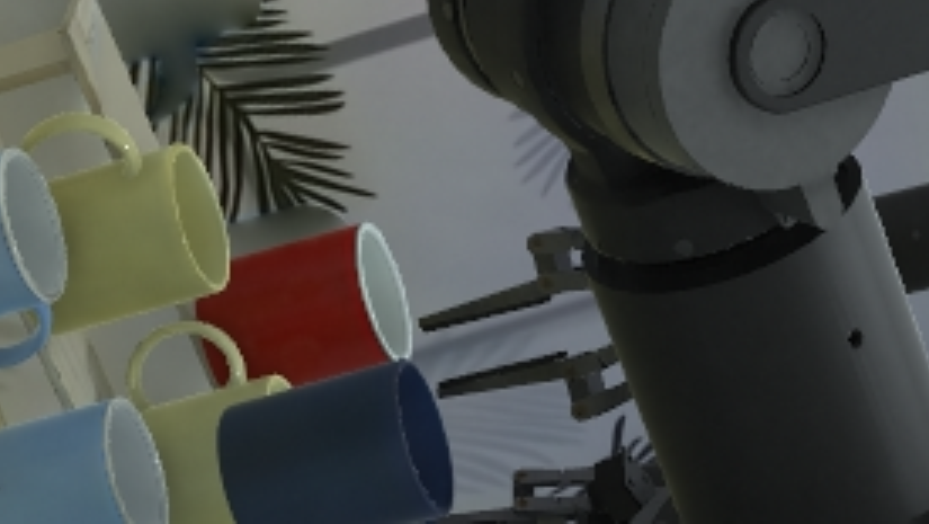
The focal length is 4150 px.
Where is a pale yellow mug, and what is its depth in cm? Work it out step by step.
Pixel: (153, 197)
Edge pixels: (112, 122), (144, 314)
Apparent span = √((144 - 112)² + (314 - 122)²) = 195 px
Physical span ≈ 10.3 cm
Distance = focal length · physical span / apparent span = 4150 · 10.3 / 195 = 219.2 cm
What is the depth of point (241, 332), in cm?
221.4
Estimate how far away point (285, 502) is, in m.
2.023
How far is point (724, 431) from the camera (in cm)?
142.7
